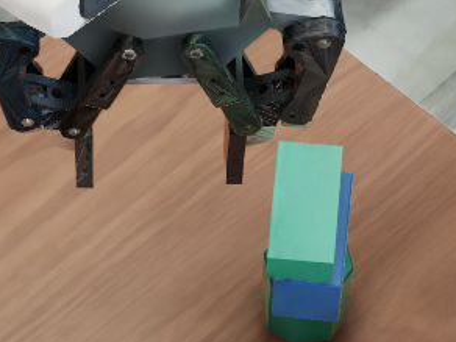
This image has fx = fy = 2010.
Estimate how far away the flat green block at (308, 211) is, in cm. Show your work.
Real size: about 2.7 cm
Endpoints: (272, 208), (337, 214)
Apparent size = sqrt((337 - 272)^2 + (214 - 208)^2) = 65 px
Depth = focal length * real size / apparent size = 2010 * 2.7 / 65 = 83.5 cm
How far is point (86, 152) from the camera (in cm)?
81.6
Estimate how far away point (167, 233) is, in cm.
93.8
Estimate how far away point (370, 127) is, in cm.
97.7
